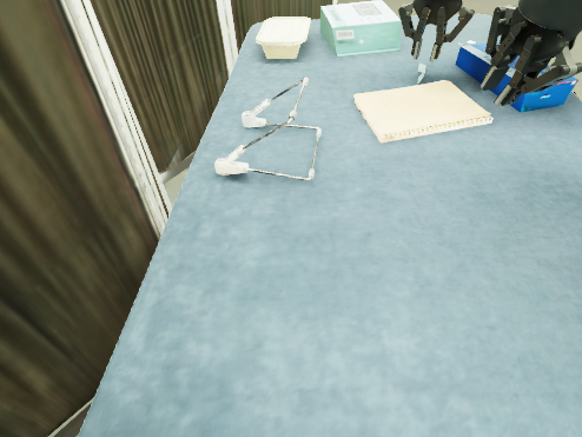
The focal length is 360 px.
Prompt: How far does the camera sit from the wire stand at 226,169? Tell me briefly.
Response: In this image, the depth of the wire stand at 226,169 is roughly 56.9cm.

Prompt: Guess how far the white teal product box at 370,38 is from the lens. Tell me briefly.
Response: The camera sees the white teal product box at 370,38 at a depth of 85.7cm.

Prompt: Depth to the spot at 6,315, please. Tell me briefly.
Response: The spot at 6,315 lies at roughly 56.6cm from the camera.

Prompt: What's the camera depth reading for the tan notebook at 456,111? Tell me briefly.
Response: The camera is separated from the tan notebook at 456,111 by 67.4cm.

